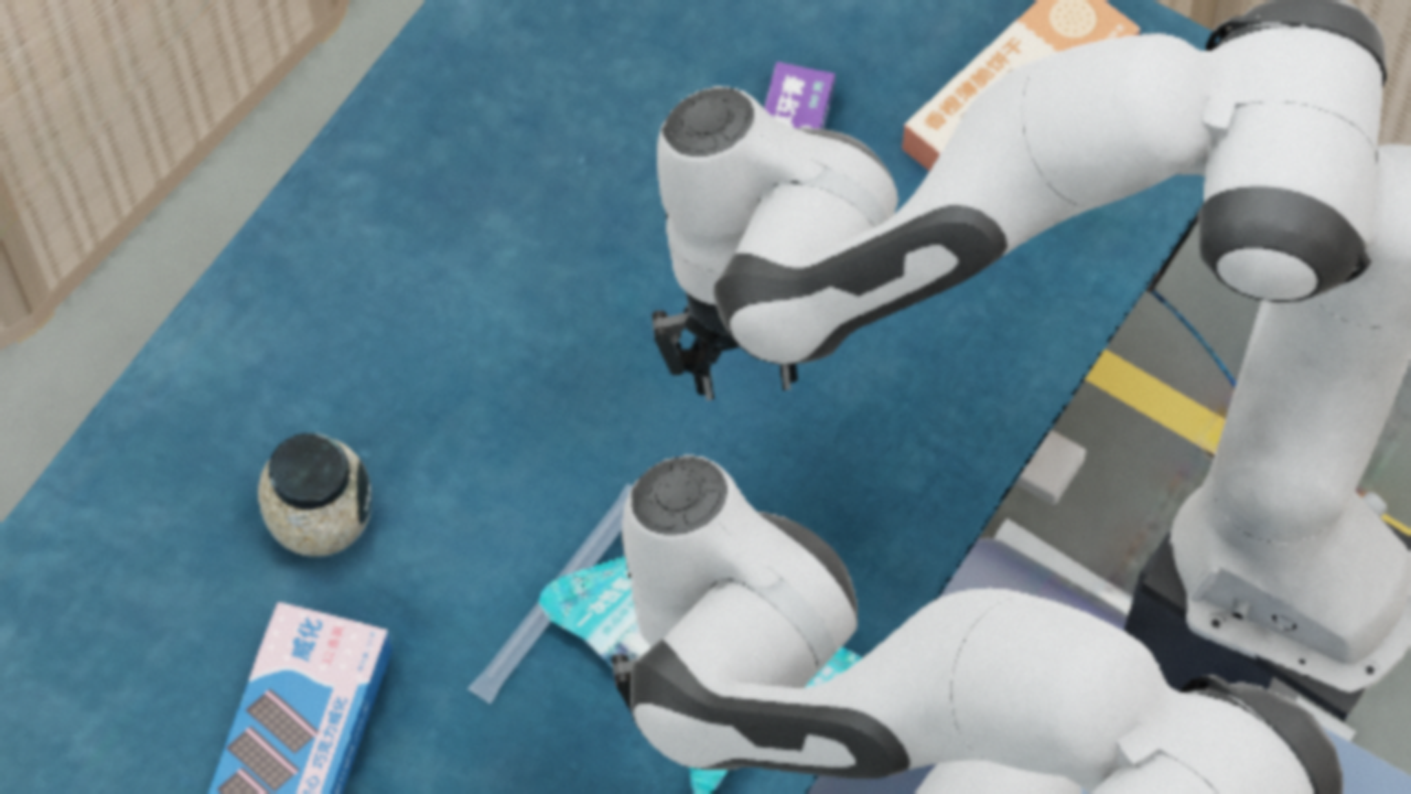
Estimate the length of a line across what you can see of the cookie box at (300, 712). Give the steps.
Actual size: about 10.2 cm
Edges: (245, 692), (361, 734)
Size in pixels = sqrt((361 - 245)^2 + (734 - 692)^2) = 123 px
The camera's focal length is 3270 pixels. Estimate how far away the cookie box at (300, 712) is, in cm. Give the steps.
Distance = focal length * actual size / size in pixels = 3270 * 10.2 / 123 = 271.2 cm
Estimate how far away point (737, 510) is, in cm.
228.3
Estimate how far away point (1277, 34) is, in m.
2.21
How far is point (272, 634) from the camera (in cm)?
273.3
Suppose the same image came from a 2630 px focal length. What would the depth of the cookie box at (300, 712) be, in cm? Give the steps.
Distance = focal length * actual size / size in pixels = 2630 * 10.2 / 123 = 218.1 cm
